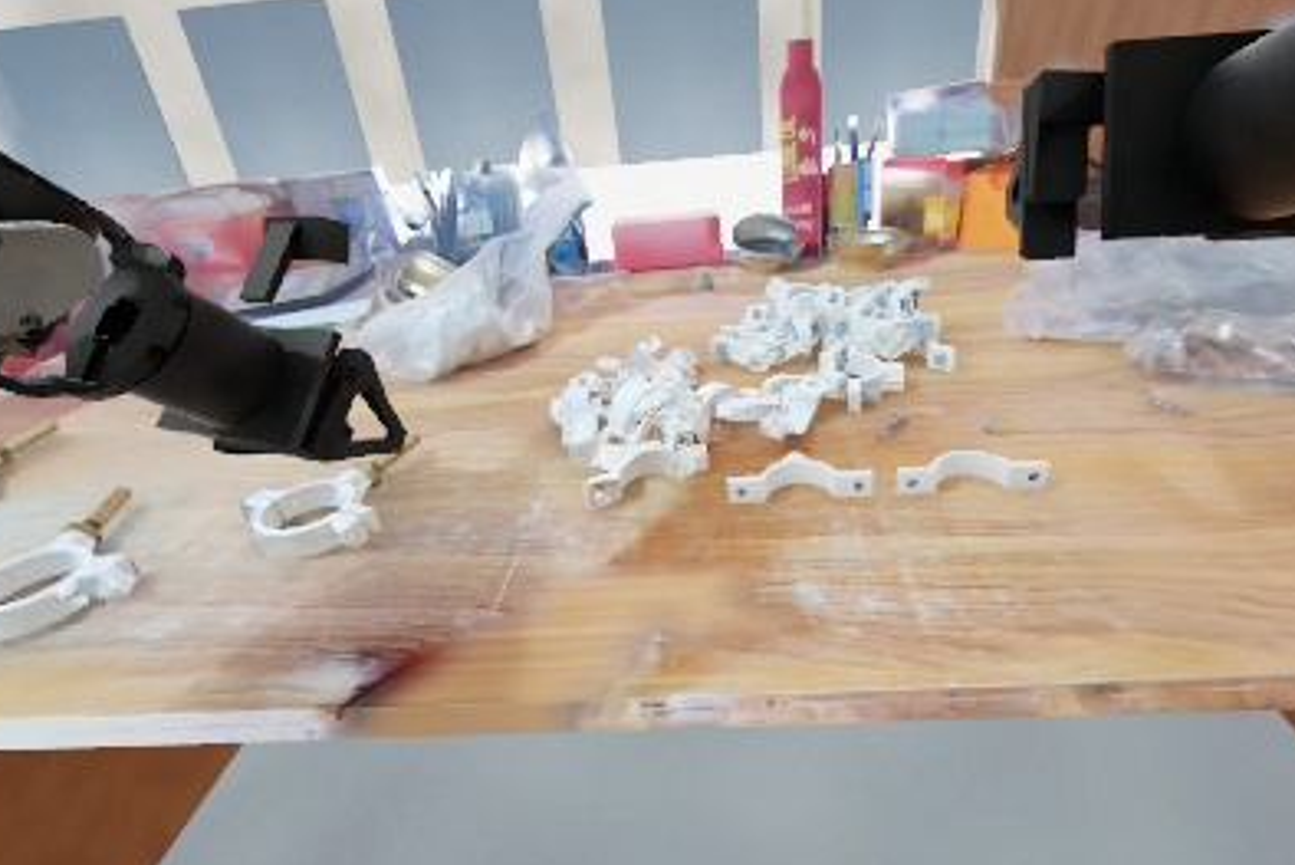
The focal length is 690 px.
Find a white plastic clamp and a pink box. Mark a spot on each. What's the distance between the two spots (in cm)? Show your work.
White plastic clamp: pixel (787, 471), depth ≈ 42.3 cm
Pink box: pixel (688, 231), depth ≈ 87.7 cm
Difference across the image ≈ 28.6 cm
Depth difference = 87.7 - 42.3 = 45.4 cm
Total distance = √(difference across the image² + depth difference²) = √(28.6² + 45.4²) = 53.7 cm
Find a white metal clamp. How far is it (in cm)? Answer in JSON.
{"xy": [317, 494], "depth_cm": 44.2}
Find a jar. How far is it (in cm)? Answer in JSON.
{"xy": [918, 202], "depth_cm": 84.8}
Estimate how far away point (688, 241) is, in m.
0.88
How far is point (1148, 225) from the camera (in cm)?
23.7
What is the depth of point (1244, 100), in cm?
20.4
